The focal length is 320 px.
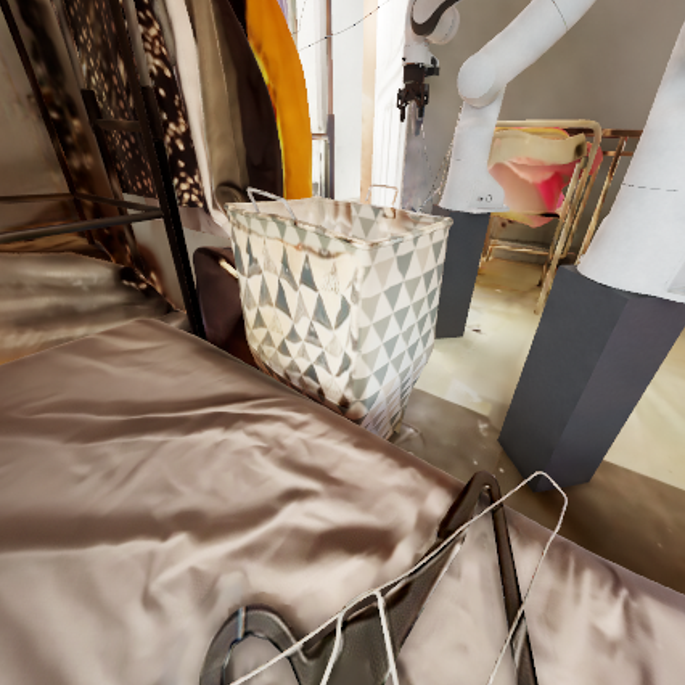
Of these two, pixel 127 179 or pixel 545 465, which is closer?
pixel 545 465

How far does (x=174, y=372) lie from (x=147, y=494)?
209 mm

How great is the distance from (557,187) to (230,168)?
113.3 centimetres

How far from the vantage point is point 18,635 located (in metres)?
0.283

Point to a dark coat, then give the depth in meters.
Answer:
(264, 134), 0.746 meters

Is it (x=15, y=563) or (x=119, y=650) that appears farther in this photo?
(x=15, y=563)

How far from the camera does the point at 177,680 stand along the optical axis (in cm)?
26.1

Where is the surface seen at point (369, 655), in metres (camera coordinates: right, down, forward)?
(0.024, 0.226, 0.258)

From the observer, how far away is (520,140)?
3.401ft

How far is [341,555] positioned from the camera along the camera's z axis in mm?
316

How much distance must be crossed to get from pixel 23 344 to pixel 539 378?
112.8cm

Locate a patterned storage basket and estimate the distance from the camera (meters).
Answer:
(360,293), 0.430 meters

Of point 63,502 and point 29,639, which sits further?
point 63,502

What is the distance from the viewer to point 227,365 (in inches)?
21.56

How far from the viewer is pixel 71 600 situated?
299 mm

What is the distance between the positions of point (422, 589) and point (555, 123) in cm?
132.4

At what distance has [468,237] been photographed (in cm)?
97.3

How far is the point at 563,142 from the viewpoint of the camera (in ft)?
3.213

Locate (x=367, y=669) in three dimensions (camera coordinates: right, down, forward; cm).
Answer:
(2.2, 23.0, 25.2)
